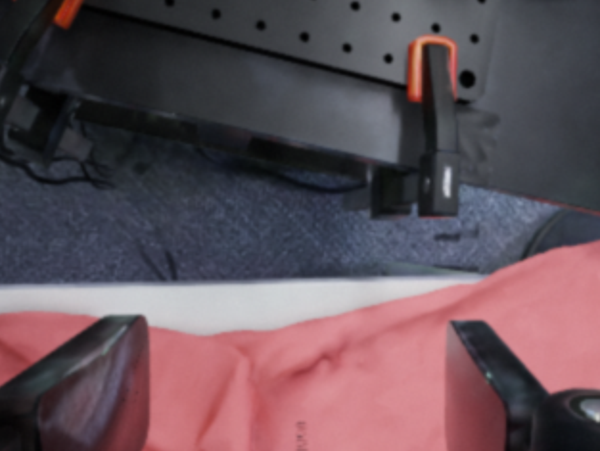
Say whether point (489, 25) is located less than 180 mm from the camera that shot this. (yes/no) no
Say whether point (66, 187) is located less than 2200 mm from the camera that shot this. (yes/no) yes
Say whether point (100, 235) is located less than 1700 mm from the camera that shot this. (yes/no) yes
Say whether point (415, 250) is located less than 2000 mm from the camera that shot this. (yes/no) yes
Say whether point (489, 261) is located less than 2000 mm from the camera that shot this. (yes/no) yes
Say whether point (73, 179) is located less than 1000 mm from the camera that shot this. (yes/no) yes
